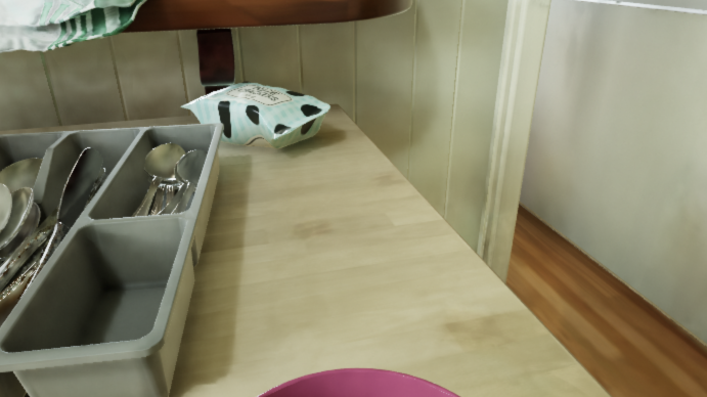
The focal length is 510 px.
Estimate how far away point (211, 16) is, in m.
0.500
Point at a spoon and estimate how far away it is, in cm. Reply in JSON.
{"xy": [169, 155], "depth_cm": 46.4}
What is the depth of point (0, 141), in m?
0.449
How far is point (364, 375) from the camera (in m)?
0.139
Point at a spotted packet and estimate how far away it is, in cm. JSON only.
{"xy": [264, 104], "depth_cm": 51.0}
